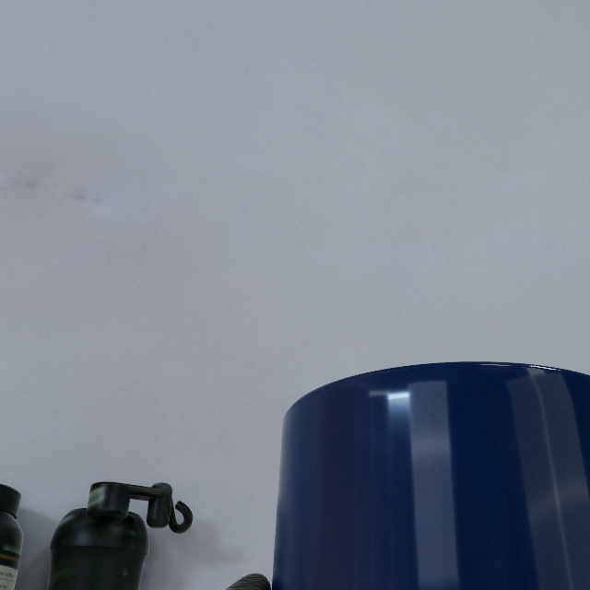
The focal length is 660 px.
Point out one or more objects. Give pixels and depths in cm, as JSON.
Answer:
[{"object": "black shaker bottle", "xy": [120, 546], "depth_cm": 60.9}]

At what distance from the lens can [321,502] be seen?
12.2 cm

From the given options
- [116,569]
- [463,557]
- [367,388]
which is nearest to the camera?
[463,557]

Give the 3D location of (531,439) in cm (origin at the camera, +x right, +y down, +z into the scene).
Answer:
(4.0, 2.5, 11.3)

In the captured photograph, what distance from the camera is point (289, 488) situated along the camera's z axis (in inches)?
5.27

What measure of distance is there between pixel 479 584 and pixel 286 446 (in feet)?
0.169

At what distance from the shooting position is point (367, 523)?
4.45 inches

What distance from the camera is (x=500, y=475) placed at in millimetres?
110

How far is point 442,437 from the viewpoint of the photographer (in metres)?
0.114

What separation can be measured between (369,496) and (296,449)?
24 millimetres

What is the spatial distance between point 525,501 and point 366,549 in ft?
0.090

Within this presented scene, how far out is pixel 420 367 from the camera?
0.122 metres

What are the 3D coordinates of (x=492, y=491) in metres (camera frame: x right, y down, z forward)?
(0.033, 0.032, 0.108)

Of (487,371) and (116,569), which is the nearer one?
(487,371)

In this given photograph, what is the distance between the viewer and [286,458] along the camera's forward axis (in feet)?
0.458

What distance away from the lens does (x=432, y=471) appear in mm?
112

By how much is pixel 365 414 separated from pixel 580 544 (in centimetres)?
4.1

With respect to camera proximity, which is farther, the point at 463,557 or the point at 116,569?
the point at 116,569
